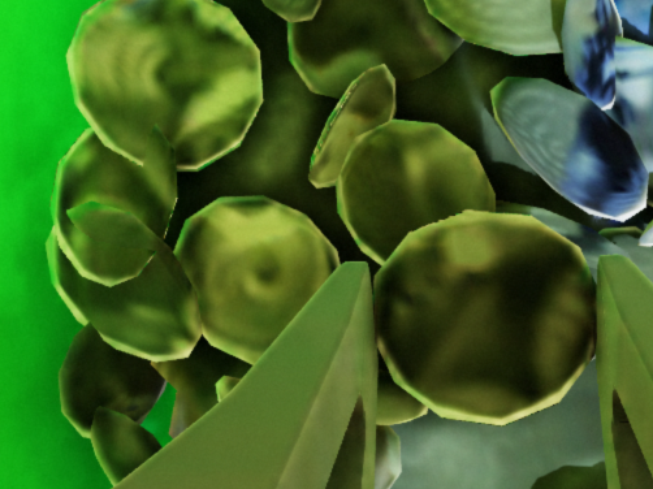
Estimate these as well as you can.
Q: does the dark green disc at (519, 327) exceed 5 centimeters in distance from the camera
A: yes
Q: Given point (592, 366) and point (463, 316), return the one closer to the camera. Answer in a sentence.
A: Point (463, 316) is nearer.
Q: How far is point (579, 423) from me, looking through this camera, in centimeters? Tell me briefly.
A: 16 centimeters, roughly.
Q: What's the depth of point (580, 390) in this frame, in centimeters? Tell me briefly.
A: About 16 centimeters.
Q: Compute the depth of point (497, 299) in camera coordinates. (Unit: centimeters) Answer in a sentence.
A: It's about 12 centimeters away.
Q: What distance is point (230, 61) from the camera at, in centimeters? Answer in a sentence.
A: The camera is 14 centimeters from point (230, 61).
Q: What's the z-distance of point (284, 286) from the camera, in centimeters? Tell me briefly.
A: Close to 15 centimeters.
